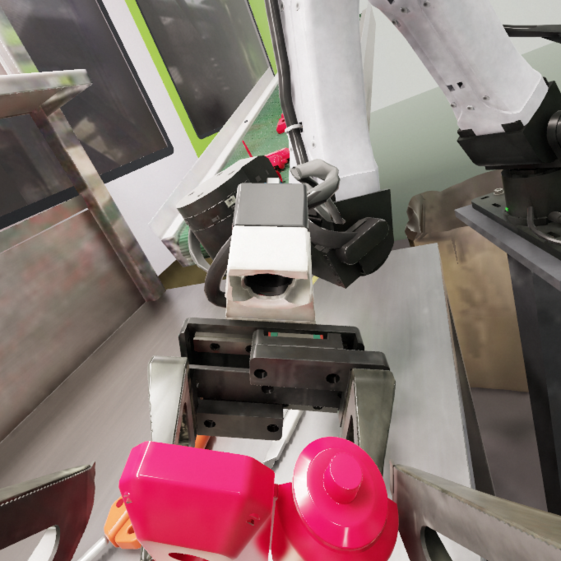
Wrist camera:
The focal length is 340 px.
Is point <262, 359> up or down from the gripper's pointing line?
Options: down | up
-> up
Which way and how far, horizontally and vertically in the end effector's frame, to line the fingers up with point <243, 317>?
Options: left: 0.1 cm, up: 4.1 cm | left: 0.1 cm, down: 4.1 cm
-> left: 0.1 cm, up: 4.1 cm
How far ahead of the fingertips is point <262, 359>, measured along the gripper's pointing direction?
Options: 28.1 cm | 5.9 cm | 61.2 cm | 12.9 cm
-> 5.9 cm
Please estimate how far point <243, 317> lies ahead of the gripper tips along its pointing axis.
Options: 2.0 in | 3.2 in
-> 3.2 in
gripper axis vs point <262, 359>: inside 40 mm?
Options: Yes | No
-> Yes
